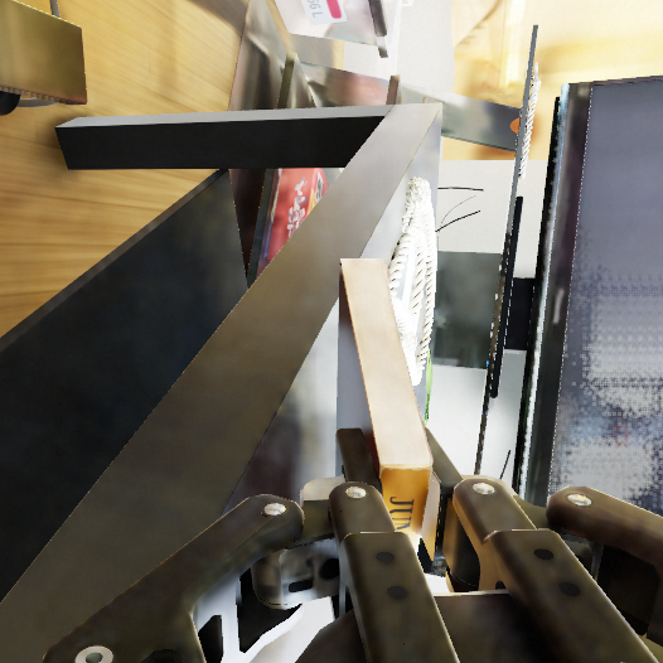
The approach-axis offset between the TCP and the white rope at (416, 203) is 31 cm.
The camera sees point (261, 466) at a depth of 21 cm.
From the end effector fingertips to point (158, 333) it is 43 cm.
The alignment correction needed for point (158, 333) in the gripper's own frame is 14 cm left and 5 cm down.
